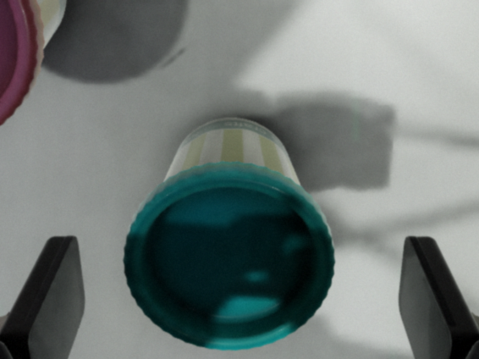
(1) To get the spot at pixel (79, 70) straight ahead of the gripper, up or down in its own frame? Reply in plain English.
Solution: For pointing at the spot at pixel (79, 70), the required vertical shift in the gripper frame is up.
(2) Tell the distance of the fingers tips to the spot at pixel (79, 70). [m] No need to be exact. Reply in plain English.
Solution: The distance from the fingertips to the spot at pixel (79, 70) is 0.07 m.
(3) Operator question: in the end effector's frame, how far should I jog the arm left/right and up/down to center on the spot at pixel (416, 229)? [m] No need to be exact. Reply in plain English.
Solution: The in-plane displacement from the gripper axis to the spot at pixel (416, 229) amounts to 0.06 m to the right and 0.02 m down.
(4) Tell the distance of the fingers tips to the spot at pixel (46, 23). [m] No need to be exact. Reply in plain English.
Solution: The distance from the fingertips to the spot at pixel (46, 23) is 0.07 m.
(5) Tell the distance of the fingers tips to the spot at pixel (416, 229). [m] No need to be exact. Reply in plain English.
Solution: The distance from the fingertips to the spot at pixel (416, 229) is 0.08 m.
